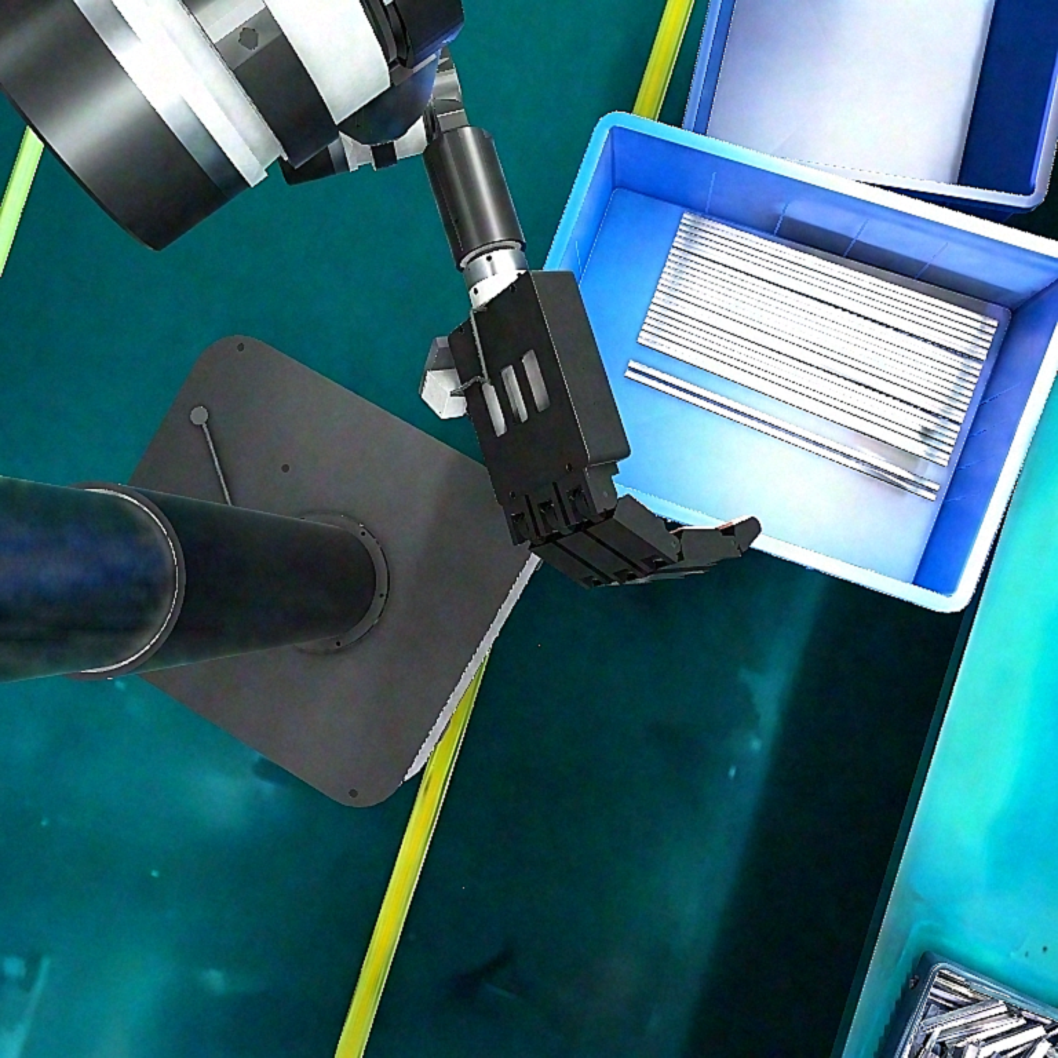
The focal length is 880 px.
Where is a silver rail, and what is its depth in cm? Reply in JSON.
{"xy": [637, 365], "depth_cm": 110.7}
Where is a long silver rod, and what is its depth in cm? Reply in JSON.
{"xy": [933, 396], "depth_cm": 106.4}
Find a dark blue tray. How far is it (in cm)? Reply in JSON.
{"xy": [896, 1049], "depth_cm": 86.5}
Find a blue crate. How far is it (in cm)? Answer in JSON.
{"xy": [831, 529], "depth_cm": 107.2}
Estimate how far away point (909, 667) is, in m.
1.586
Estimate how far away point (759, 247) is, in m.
1.099
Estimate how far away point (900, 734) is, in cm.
158.0
